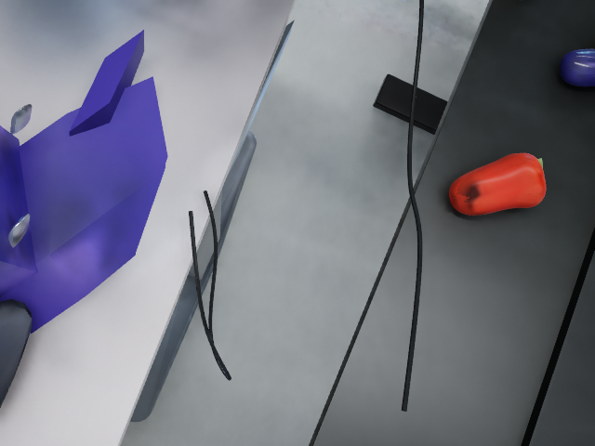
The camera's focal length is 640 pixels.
Q: what is distance of the red pepper toy seen at (526, 183) to the camera
Give it in mm.
A: 512 mm.
Q: In this picture, how far from the camera is the point at (559, 348) (mm)?
A: 540 mm.
Q: Camera-to-point at (448, 25) range (mm)?
A: 1353 mm.
Q: Looking at this photo, what's the depth of the point at (582, 55) (mm)?
A: 555 mm.
Q: What's the z-distance of the point at (232, 246) from the camera (mm)?
A: 1236 mm.
Q: Check if the point at (509, 80) is closer to camera than the point at (255, 247). (yes/no)
A: Yes.
Q: depth from camera for the point at (473, 386)
Give it in mm.
A: 536 mm.
